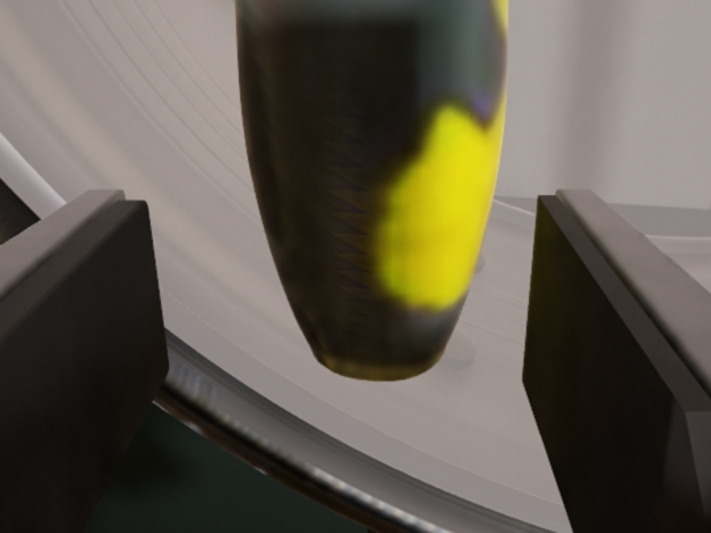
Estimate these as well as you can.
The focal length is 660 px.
- left or right from the fingertips to the surface at (252,442): left
- fingertips → the surface at (315,442) (mm): 50
- Aim at the surface at (355,495) image vertical direction: down
- the surface at (355,495) distance along gripper axis (mm): 18
- the surface at (252,442) forward offset from fingertips along the tool axis (mm): 20
